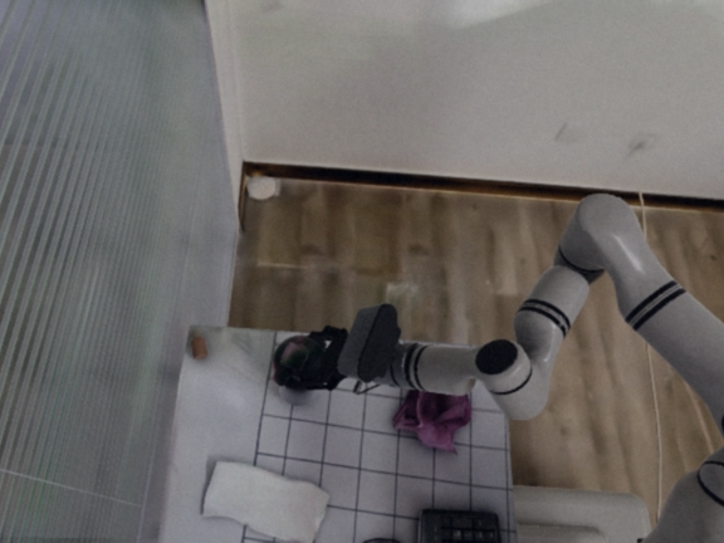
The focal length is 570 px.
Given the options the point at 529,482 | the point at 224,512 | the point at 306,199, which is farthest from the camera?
the point at 306,199

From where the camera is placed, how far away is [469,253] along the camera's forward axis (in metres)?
2.137

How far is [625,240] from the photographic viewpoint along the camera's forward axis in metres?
0.657

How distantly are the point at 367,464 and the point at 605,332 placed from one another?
1.349m

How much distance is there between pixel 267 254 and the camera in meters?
2.023

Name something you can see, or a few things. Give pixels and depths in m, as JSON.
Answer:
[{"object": "purple cloth", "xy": [450, 411], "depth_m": 1.051}, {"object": "white paper towel", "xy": [239, 492], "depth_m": 0.969}]

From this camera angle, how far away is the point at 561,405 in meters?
1.930

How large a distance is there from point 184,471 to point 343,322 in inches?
40.01

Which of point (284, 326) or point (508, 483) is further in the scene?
point (284, 326)

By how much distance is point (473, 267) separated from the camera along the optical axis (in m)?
2.114

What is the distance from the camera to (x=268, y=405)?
1052 millimetres

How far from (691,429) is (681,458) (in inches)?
4.37

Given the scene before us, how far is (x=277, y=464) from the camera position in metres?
1.010

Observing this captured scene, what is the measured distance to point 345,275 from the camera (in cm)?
202.8

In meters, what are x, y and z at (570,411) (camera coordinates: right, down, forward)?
(0.686, 0.464, 1.925)

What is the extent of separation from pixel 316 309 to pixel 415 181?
64.4 cm

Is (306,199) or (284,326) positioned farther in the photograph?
(306,199)

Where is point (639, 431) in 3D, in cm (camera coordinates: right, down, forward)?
(90.9, 52.8, 192.7)
